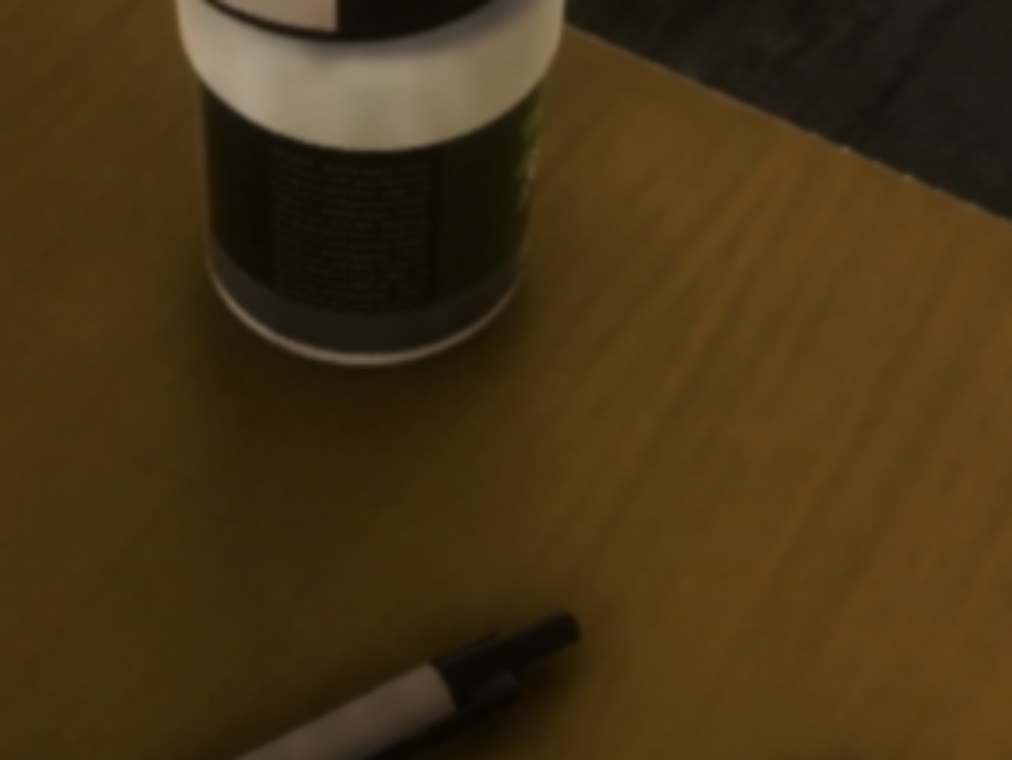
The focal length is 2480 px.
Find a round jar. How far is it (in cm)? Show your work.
Position in the image: (320, 260)
Opposite edges: (203, 214), (531, 220)
Apparent size = sqrt((531 - 203)^2 + (220 - 214)^2) = 328 px
Real size ≈ 5.5 cm
Distance from the camera = focal length * real size / apparent size = 2480 * 5.5 / 328 = 41.6 cm
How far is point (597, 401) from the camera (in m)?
0.42
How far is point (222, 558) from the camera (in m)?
0.40
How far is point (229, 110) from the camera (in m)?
0.38
